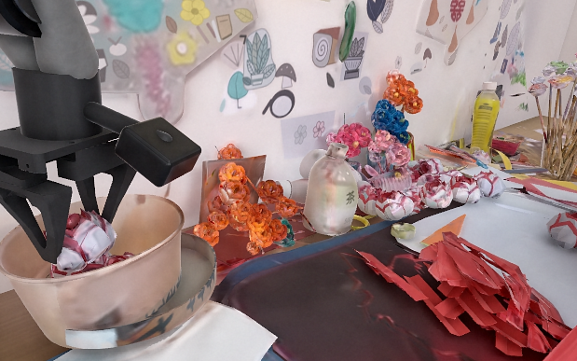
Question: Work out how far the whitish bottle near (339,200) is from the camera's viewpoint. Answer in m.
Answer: roughly 0.570 m

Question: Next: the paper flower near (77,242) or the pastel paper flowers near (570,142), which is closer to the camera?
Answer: the paper flower

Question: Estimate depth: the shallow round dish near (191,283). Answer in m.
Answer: roughly 0.396 m

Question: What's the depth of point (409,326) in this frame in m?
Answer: roughly 0.399 m

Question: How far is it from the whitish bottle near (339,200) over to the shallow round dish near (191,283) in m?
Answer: roughly 0.249 m

